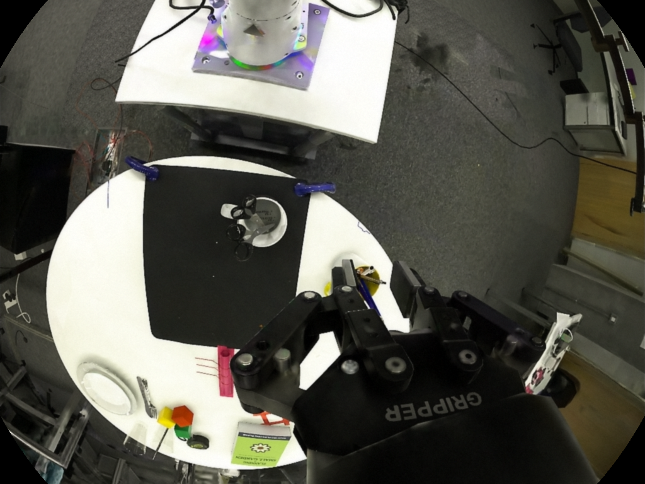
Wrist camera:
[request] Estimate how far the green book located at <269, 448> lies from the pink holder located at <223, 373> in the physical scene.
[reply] Close to 39.8 cm.
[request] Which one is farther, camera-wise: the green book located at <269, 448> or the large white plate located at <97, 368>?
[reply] I'd go with the green book.
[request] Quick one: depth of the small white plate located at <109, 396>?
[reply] The camera is 51.1 cm from the small white plate located at <109, 396>.
